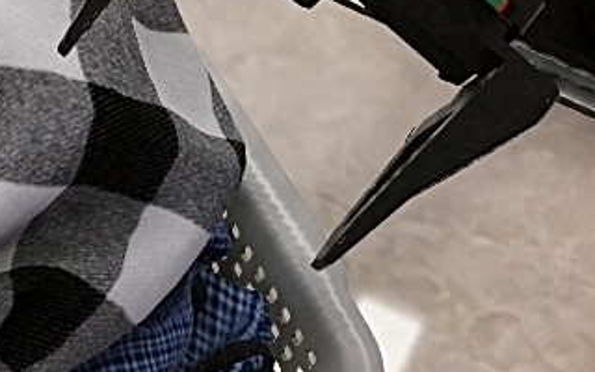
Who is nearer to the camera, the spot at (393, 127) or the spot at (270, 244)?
The spot at (270, 244)

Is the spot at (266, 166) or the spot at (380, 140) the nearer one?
The spot at (266, 166)

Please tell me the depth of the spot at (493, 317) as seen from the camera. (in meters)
1.03 metres

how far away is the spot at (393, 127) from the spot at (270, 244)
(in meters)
0.17 metres

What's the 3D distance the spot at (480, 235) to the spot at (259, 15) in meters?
0.15 metres

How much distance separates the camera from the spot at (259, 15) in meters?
1.10 metres

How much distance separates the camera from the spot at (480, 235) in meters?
1.05 metres

